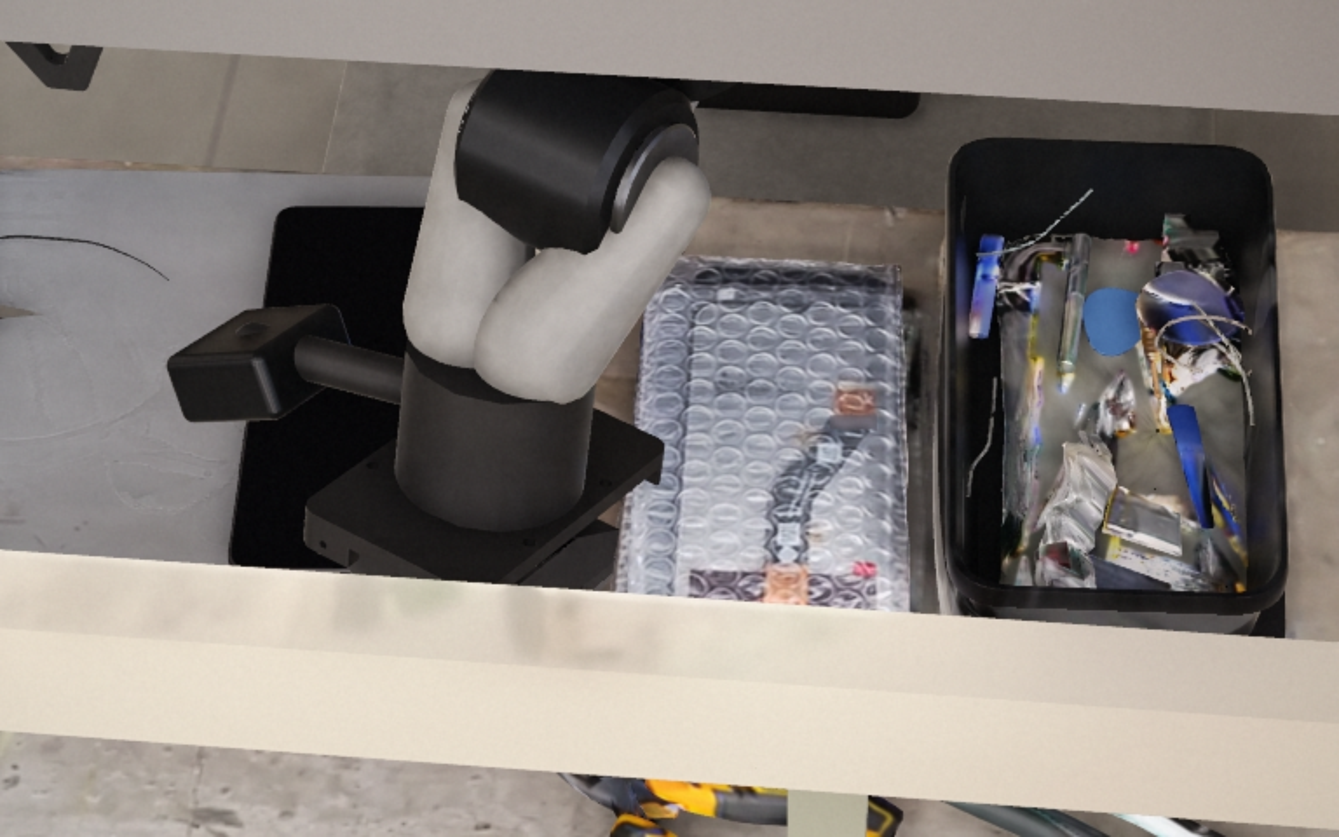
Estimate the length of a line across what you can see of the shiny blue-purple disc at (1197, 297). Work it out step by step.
Real span ≈ 3.6 cm
Endpoints: (1136, 306), (1237, 292)
Apparent span = √((1237 - 1136)² + (306 - 292)²) = 102 px
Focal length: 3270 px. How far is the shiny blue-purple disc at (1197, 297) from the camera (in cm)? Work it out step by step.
Distance = focal length · real span / apparent span = 3270 · 3.6 / 102 = 115.4 cm
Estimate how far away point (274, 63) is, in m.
2.02
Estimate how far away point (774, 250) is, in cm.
119.0
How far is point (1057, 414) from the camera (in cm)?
113.1
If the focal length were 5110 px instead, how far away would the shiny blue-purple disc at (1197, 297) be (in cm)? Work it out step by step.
Distance = focal length · real span / apparent span = 5110 · 3.6 / 102 = 180.4 cm
